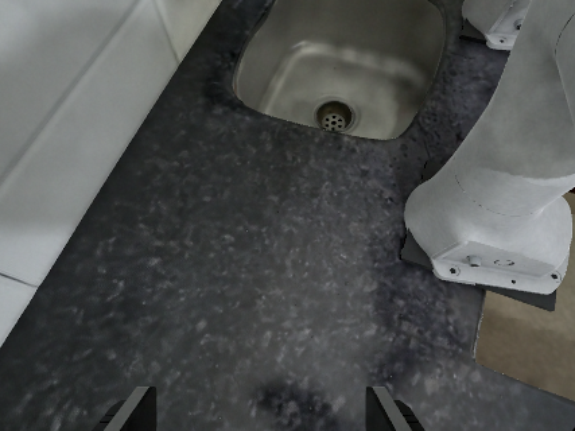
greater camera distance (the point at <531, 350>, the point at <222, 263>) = point at <531, 350>
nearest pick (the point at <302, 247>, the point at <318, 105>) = point at <302, 247>
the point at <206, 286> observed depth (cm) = 52.4
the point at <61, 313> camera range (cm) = 50.9
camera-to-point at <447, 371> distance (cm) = 48.0
